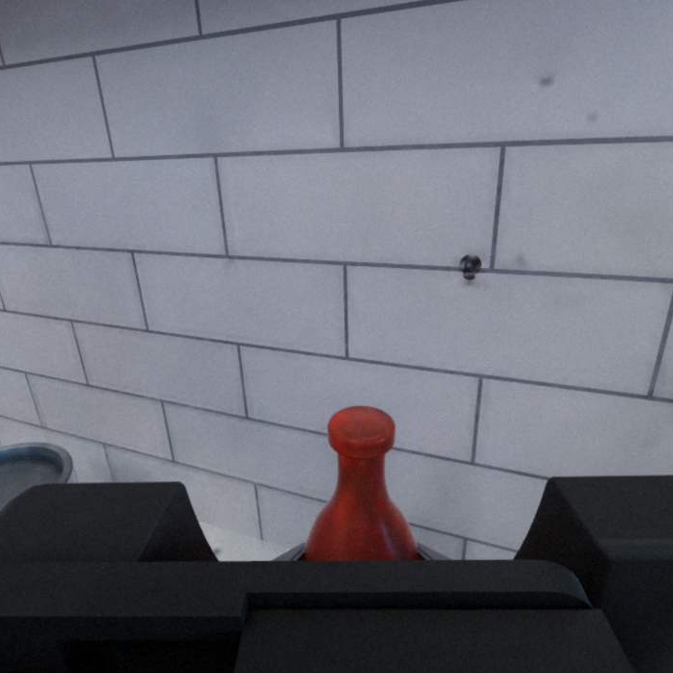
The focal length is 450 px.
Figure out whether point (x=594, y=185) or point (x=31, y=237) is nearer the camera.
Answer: The closer one is point (x=594, y=185).
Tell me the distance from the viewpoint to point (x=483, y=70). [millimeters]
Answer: Approximately 123 mm.
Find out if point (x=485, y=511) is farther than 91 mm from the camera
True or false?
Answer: True
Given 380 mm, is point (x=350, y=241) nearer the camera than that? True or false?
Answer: True
